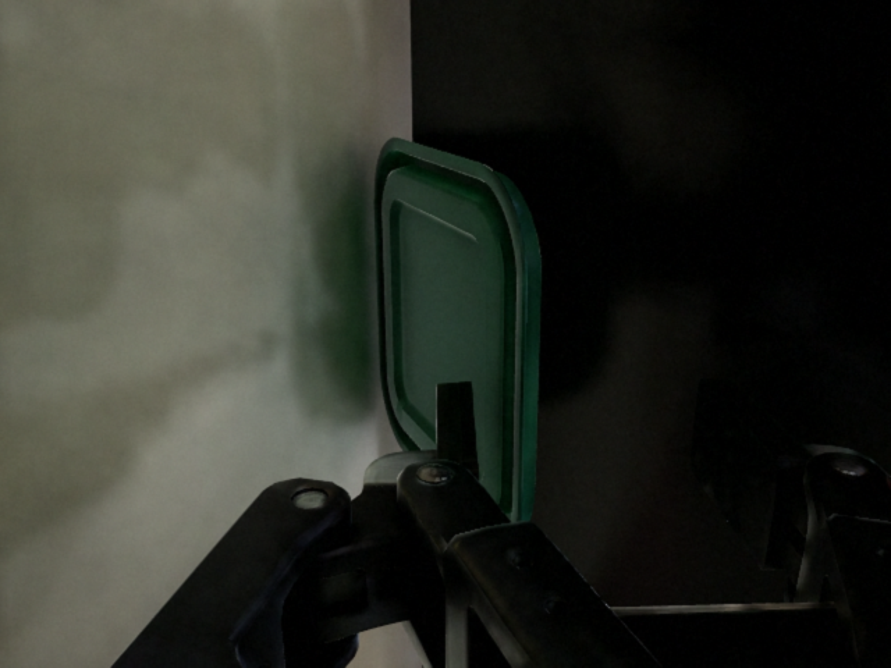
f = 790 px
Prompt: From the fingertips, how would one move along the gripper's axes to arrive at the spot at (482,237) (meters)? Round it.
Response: 0.02 metres left; 0.04 metres up; 0.01 metres forward.

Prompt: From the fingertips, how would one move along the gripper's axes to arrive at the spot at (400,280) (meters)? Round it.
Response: 0.04 metres left; 0.01 metres up; 0.06 metres forward.

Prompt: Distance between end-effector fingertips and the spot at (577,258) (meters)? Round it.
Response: 0.05 metres.

